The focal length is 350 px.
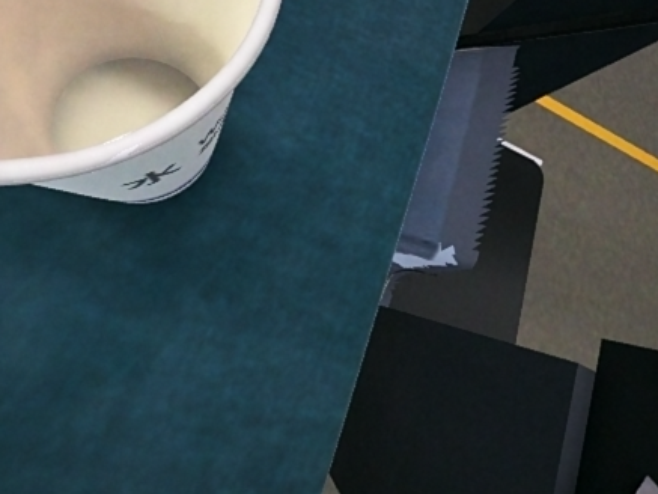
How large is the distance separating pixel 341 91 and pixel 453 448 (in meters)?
0.199

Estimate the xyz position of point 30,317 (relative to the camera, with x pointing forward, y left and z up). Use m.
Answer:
(0.104, 0.093, -0.020)

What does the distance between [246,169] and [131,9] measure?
0.062m

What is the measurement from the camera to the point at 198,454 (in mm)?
121

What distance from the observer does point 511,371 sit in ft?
0.668

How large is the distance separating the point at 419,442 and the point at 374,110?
0.667 feet

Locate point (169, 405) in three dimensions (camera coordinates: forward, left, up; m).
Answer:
(0.118, 0.053, -0.048)

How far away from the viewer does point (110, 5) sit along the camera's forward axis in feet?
0.274

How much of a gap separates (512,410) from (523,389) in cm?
1.1

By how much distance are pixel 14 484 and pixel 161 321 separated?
2.20 inches

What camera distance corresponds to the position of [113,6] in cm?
8.4

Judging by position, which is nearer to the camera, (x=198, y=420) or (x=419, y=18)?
(x=198, y=420)

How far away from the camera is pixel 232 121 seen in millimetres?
124

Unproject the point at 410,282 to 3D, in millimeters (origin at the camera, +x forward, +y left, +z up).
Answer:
(779, -164, -55)

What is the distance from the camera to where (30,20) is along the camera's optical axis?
7.5 cm

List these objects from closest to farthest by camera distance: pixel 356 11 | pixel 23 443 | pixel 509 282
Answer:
pixel 23 443 < pixel 356 11 < pixel 509 282

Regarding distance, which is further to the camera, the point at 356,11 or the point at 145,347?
the point at 356,11

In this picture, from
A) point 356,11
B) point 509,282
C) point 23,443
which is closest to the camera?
point 23,443

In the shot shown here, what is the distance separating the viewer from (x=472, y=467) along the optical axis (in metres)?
0.205

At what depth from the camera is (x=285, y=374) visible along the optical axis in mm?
130

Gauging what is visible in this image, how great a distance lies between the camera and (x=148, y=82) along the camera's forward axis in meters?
0.108

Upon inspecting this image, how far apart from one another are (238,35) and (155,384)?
10.8 centimetres
